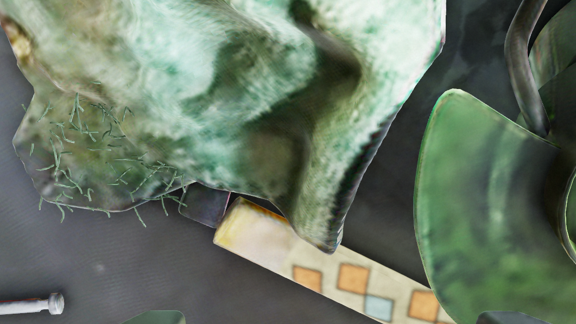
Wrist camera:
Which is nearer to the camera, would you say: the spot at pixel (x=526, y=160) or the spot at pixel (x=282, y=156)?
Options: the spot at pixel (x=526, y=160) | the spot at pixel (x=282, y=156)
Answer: the spot at pixel (x=526, y=160)
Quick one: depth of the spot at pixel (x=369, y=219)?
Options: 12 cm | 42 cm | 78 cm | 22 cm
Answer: 22 cm
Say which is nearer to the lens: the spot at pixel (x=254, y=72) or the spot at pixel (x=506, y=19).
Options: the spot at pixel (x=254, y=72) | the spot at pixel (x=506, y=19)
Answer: the spot at pixel (x=254, y=72)
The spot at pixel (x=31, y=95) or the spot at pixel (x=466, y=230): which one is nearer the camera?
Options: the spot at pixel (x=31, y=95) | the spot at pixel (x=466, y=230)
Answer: the spot at pixel (x=466, y=230)
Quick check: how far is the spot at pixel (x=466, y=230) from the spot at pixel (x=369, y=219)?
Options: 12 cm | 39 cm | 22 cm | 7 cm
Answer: 7 cm
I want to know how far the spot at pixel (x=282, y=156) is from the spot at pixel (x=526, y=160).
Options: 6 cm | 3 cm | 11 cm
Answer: 6 cm
